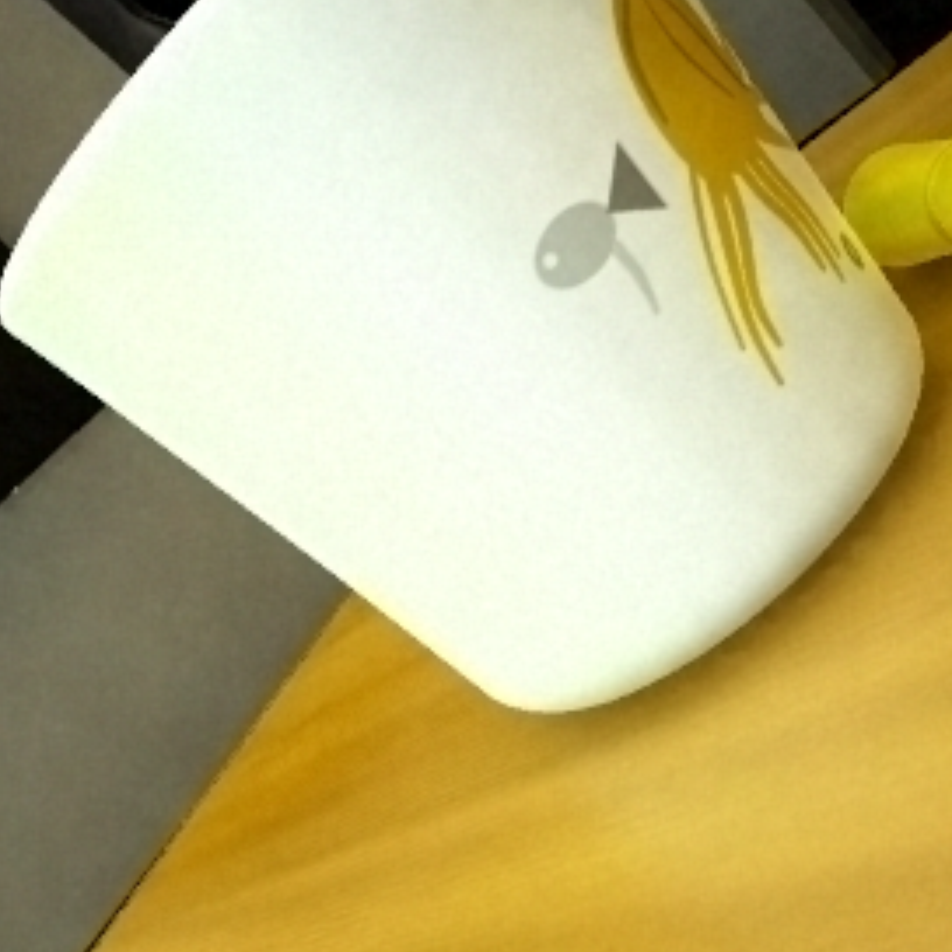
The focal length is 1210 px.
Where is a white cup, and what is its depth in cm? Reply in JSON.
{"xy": [344, 239], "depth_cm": 12.0}
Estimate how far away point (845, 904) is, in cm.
9.7
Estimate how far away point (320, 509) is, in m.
0.143
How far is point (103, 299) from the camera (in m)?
0.130
